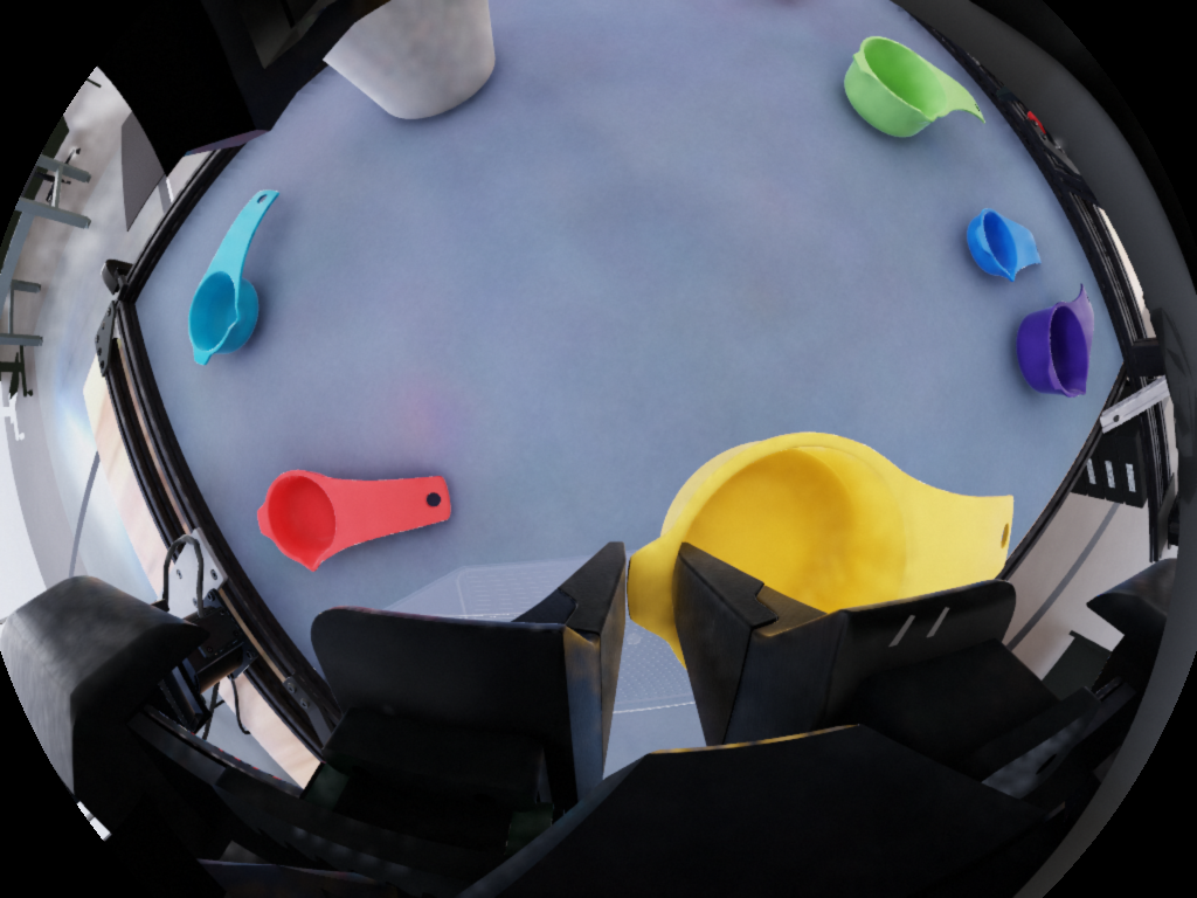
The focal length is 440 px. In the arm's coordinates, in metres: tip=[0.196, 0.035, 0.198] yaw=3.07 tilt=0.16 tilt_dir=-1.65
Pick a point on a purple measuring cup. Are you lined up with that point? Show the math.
Purple measuring cup: at (1045, 333)
Where the gripper would land: (628, 478)
Offset right in the image ≈ 0.316 m
Offset up in the image ≈ 0.106 m
Image right, in the arm's axes = (cos(yaw), sin(yaw)) = (cos(3.07), sin(3.07)) = (-0.997, 0.072)
Image up, in the arm's axes = (-sin(yaw), cos(yaw)) = (-0.072, -0.997)
Move = offset right × image right + offset up × image up = 0.316 × (-0.997, 0.072) + 0.106 × (-0.072, -0.997) = (-0.323, -0.083) m
New position = tip + move = (0.196, 0.035) + (-0.323, -0.083) = (-0.127, -0.048) m
Length of the move = √((-0.323)² + (-0.083)²) = 0.333 m
Lined up (within 0.02 m)? 0.333 ≥ 0.02, so no
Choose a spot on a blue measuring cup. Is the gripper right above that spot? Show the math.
Blue measuring cup: at (990, 241)
Where the gripper would land: (628, 478)
Offset right in the image ≈ 0.303 m
Offset up in the image ≈ 0.187 m
Image right, in the arm's axes = (cos(yaw), sin(yaw)) = (cos(3.07), sin(3.07)) = (-0.997, 0.072)
Image up, in the arm's axes = (-sin(yaw), cos(yaw)) = (-0.072, -0.997)
Move = offset right × image right + offset up × image up = 0.303 × (-0.997, 0.072) + 0.187 × (-0.072, -0.997) = (-0.316, -0.165) m
New position = tip + move = (0.196, 0.035) + (-0.316, -0.165) = (-0.120, -0.130) m
Length of the move = √((-0.316)² + (-0.165)²) = 0.356 m
Lined up (within 0.02 m)? 0.356 ≥ 0.02, so no
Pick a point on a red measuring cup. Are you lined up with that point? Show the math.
Red measuring cup: at (351, 518)
Where the gripper would land: (628, 478)
Offset right in the image ≈ -0.168 m
Offset up in the image ≈ -0.022 m
Image right, in the arm's axes = (cos(yaw), sin(yaw)) = (cos(3.07), sin(3.07)) = (-0.997, 0.072)
Image up, in the arm's axes = (-sin(yaw), cos(yaw)) = (-0.072, -0.997)
Move = offset right × image right + offset up × image up = -0.168 × (-0.997, 0.072) + (-0.022) × (-0.072, -0.997) = (0.169, 0.010) m
New position = tip + move = (0.196, 0.035) + (0.169, 0.010) = (0.365, 0.045) m
Length of the move = √(0.169² + 0.010²) = 0.169 m
Lined up (within 0.02 m)? 0.169 ≥ 0.02, so no
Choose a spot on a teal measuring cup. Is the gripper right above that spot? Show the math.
Teal measuring cup: at (223, 292)
Where the gripper would land: (628, 478)
Offset right in the image ≈ -0.316 m
Offset up in the image ≈ 0.144 m
Image right, in the arm's axes = (cos(yaw), sin(yaw)) = (cos(3.07), sin(3.07)) = (-0.997, 0.072)
Image up, in the arm's axes = (-sin(yaw), cos(yaw)) = (-0.072, -0.997)
Move = offset right × image right + offset up × image up = -0.316 × (-0.997, 0.072) + 0.144 × (-0.072, -0.997) = (0.305, -0.166) m
New position = tip + move = (0.196, 0.035) + (0.305, -0.166) = (0.501, -0.131) m
Length of the move = √(0.305² + (-0.166)²) = 0.347 m
Lined up (within 0.02 m)? 0.347 ≥ 0.02, so no
